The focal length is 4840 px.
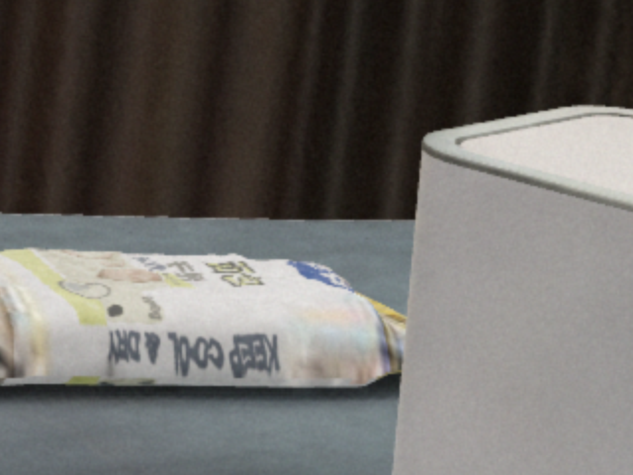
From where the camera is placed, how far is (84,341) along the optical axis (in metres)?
1.883

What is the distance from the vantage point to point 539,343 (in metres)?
1.630

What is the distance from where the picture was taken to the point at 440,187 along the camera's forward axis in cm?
164.4

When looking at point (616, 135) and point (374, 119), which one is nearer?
point (616, 135)

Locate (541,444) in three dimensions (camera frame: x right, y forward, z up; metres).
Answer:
(0.076, 1.635, -0.070)

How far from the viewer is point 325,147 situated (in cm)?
237.4

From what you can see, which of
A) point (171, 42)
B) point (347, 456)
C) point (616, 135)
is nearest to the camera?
point (616, 135)

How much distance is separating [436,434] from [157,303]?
269mm

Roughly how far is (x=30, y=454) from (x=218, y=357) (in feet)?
0.426

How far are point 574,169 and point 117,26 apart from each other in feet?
2.277

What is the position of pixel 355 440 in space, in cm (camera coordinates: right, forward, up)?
(1.5, 187.7, -7.9)

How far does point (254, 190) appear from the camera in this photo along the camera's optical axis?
236.4 centimetres

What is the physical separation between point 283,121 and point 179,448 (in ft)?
1.781

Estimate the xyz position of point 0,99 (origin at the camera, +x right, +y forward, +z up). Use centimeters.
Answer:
(-14.9, 229.0, 6.5)

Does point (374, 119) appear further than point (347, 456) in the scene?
Yes

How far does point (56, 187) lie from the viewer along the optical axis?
231.6 cm

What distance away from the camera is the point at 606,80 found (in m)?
2.435

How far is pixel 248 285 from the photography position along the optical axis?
1.942 metres

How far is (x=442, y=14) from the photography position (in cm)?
238.3

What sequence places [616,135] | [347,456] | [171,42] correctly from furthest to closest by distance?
[171,42], [347,456], [616,135]

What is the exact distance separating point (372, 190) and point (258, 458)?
22.39 inches

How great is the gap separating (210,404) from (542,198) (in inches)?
12.44

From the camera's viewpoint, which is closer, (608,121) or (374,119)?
(608,121)
